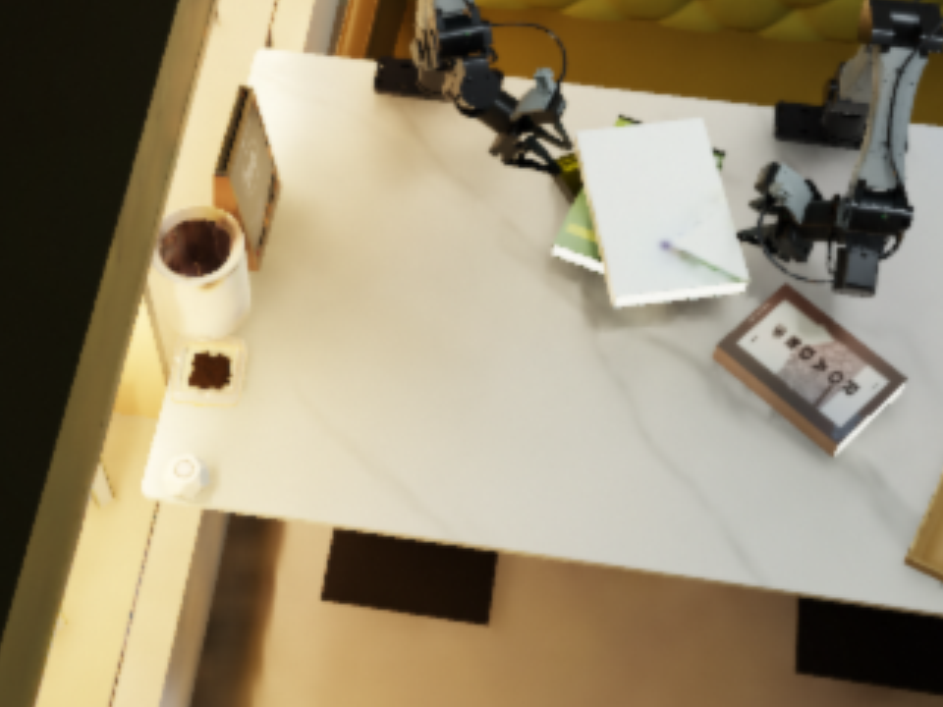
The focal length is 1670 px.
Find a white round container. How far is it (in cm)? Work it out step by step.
Position in the image: (213, 260)
Edge pixels: (200, 206), (200, 335)
Size in pixels = 335 - 206 = 129 px
Physical size: about 18.4 cm
Distance = focal length * physical size / size in pixels = 1670 * 18.4 / 129 = 238.2 cm
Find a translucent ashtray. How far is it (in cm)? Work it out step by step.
Position in the image: (195, 357)
Edge pixels: (173, 365), (244, 375)
Size in pixels = sqrt((244 - 173)^2 + (375 - 365)^2) = 72 px
Physical size: about 10.3 cm
Distance = focal length * physical size / size in pixels = 1670 * 10.3 / 72 = 238.9 cm
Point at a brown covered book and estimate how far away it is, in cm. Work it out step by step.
Position in the image: (823, 378)
Edge pixels: (748, 317), (871, 419)
Size in pixels = sqrt((871 - 748)^2 + (419 - 317)^2) = 160 px
Physical size: about 21.8 cm
Distance = focal length * physical size / size in pixels = 1670 * 21.8 / 160 = 227.5 cm
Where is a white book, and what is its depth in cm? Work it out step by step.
Position in the image: (673, 175)
Edge pixels: (595, 228), (724, 197)
Size in pixels = sqrt((724 - 595)^2 + (228 - 197)^2) = 133 px
Physical size: about 19.5 cm
Distance = focal length * physical size / size in pixels = 1670 * 19.5 / 133 = 244.8 cm
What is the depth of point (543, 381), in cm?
235.4
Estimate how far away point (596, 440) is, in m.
2.303
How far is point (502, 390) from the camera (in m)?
2.348
